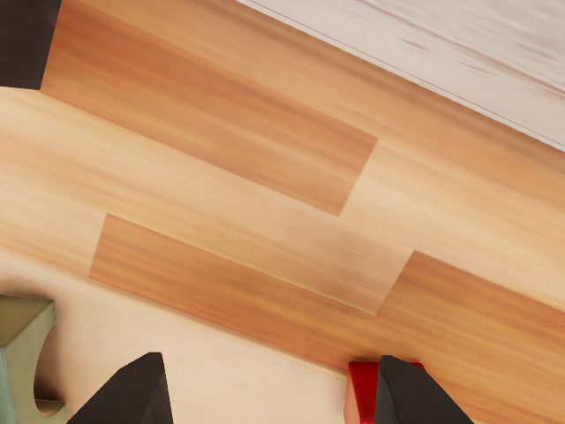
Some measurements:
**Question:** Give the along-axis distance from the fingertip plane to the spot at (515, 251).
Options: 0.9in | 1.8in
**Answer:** 1.8in

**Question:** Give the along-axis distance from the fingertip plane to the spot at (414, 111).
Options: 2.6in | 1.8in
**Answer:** 1.8in

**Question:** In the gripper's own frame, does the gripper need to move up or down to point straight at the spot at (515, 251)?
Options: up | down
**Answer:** up

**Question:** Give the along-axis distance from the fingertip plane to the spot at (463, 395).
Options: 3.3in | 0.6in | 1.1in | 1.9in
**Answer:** 1.9in

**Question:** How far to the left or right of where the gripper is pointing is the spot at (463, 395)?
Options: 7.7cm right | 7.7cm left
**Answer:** 7.7cm right

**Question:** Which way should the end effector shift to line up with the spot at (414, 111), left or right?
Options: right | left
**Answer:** right

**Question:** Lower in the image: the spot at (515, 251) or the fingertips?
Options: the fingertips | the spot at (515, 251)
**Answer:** the fingertips

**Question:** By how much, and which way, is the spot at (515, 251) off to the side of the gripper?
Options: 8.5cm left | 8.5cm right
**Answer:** 8.5cm right

